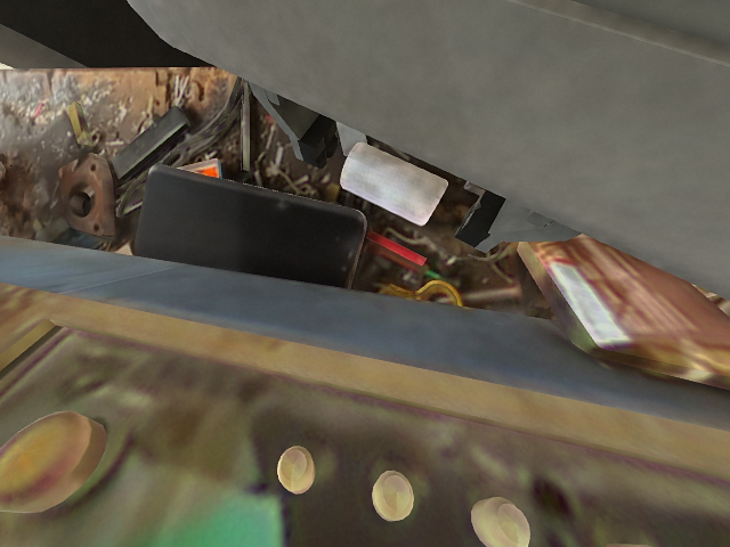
### Find the distance between the dark grey bar at (138, 149) and the white cylinder at (374, 173).
[1] 11.6 cm [2] 18.5 cm
2

### I want to know how far the thin straight rod at (245, 100) is from the camera.
[1] 8.9 cm [2] 16.7 cm
2

### What's the z-distance of the dark grey bar at (138, 149) from the camera?
[1] 26.1 cm [2] 17.4 cm [3] 7.7 cm [4] 11.5 cm
2

### Camera distance of the white cylinder at (374, 173)?
[1] 14.1 cm [2] 8.3 cm
1

### Along the viewing direction, how far away is the surface at (643, 305)?
[1] 20.5 cm [2] 10.9 cm
2

### Distance of the small yellow-green bar at (78, 121) relative to the rusty flange at (71, 180)?
[1] 0.9 cm [2] 1.6 cm [3] 2.8 cm [4] 4.8 cm
4

### What depth would a depth sensor at the camera report for the rusty flange at (71, 180)?
[1] 17.4 cm [2] 27.6 cm
1

### Okay, the small yellow-green bar at (78, 121) versus the surface at (111, 10): which one's closer to the camera?
[1] the small yellow-green bar at (78, 121) [2] the surface at (111, 10)
1

